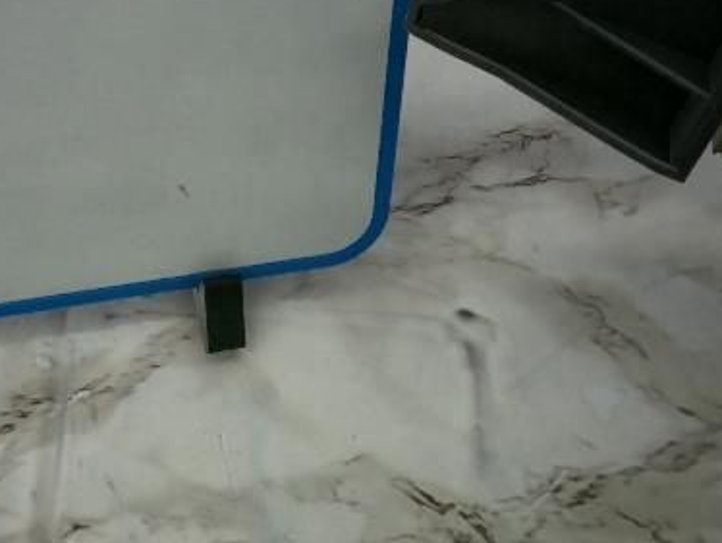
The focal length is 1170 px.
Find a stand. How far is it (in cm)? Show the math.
Pixel: (224, 306)
Edge pixels: (199, 317), (243, 310)
Apparent size = √((243 - 199)² + (317 - 310)²) = 45 px
Real size ≈ 1.6 cm
Distance = focal length · real size / apparent size = 1170 · 1.6 / 45 = 41.6 cm
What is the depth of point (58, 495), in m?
0.387
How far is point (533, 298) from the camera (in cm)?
44.9
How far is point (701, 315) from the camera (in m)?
0.457
